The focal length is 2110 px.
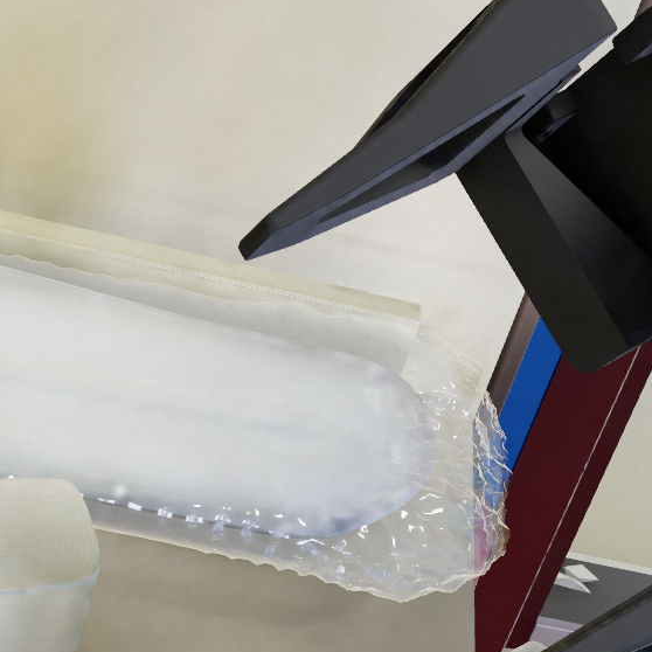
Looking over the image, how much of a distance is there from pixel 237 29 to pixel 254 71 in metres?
0.019

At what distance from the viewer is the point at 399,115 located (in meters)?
0.385

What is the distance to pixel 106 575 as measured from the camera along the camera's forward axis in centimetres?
77.1

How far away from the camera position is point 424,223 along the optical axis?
0.832 m

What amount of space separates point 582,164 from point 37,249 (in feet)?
1.371

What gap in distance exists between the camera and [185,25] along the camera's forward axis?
77.8 centimetres

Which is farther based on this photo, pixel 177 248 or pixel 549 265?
pixel 177 248

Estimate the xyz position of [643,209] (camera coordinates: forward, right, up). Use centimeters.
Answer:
(44.2, 6.7, 2.4)

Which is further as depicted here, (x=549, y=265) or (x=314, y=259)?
(x=314, y=259)

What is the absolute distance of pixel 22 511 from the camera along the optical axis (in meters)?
0.646

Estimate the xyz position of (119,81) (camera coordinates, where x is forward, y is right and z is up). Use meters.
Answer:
(0.796, -0.078, 0.092)

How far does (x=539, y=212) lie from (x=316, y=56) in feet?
1.185

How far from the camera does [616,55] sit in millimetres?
431

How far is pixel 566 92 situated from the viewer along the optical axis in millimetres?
445

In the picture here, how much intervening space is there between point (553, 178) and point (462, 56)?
0.057 meters

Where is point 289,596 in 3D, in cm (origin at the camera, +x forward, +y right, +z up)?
(78.5, -1.4, -10.0)

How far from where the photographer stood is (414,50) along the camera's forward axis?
0.780 m

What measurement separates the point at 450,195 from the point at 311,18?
0.096 m

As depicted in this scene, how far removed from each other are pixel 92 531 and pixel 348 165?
0.958ft

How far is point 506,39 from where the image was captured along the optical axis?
15.32 inches
